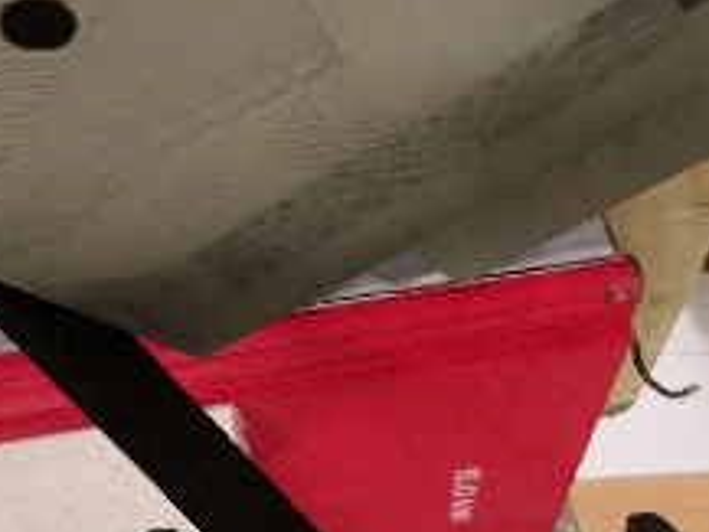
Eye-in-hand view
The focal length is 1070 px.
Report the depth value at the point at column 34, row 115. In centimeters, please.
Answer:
18.8 centimeters from the camera.
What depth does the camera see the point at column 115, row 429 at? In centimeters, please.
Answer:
Its depth is about 24.9 centimeters.
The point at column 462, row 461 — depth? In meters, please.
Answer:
It's about 0.711 meters away.
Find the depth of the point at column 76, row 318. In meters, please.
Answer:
Around 0.251 meters.
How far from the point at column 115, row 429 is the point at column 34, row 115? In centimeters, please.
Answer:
8.7 centimeters or so.
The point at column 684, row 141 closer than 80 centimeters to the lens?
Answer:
Yes.
